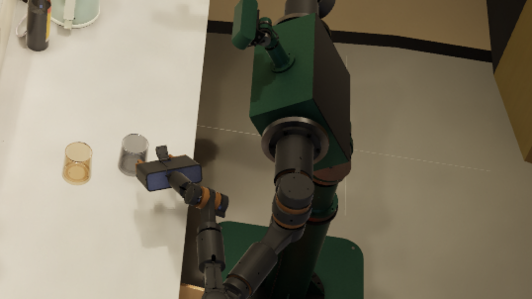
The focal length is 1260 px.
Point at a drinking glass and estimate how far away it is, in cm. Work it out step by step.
Location: (77, 167)
Edges: (76, 185), (78, 141)
Size in pixels = sqrt((78 - 76)**2 + (185 - 141)**2) = 44 px
True size ~ 11.1 cm
Depth = focal length * true size / size in pixels = 1260 * 11.1 / 44 = 317.9 cm
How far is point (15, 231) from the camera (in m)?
3.127
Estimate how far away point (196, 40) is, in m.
3.646
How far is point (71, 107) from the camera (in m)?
3.413
